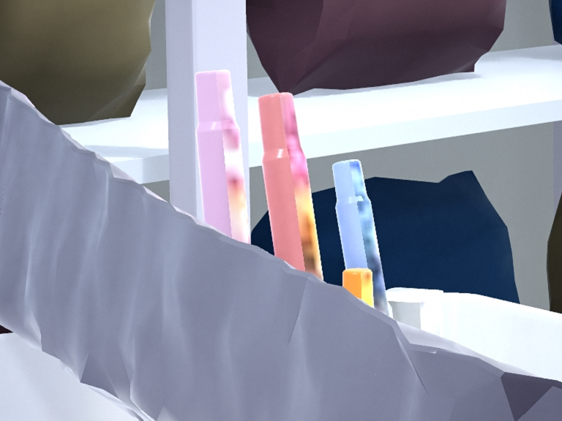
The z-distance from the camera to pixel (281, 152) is 0.76 meters.
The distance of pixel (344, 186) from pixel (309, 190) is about 0.03 meters.
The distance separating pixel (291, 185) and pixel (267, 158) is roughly 0.01 meters.
